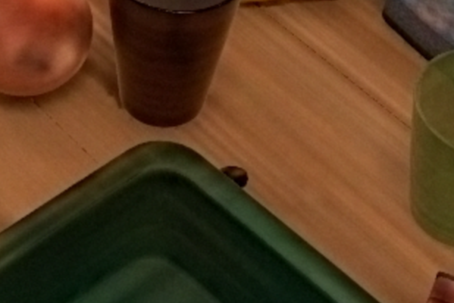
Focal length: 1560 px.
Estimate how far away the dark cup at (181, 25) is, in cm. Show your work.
Actual size ≈ 6.6 cm
Edges: (108, 0), (226, 41)
Size in pixels = sqrt((226 - 108)^2 + (41 - 0)^2) = 125 px
Depth = focal length * actual size / size in pixels = 1560 * 6.6 / 125 = 82.4 cm
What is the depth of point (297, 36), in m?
0.914
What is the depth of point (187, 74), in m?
0.817
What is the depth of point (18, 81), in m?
0.833
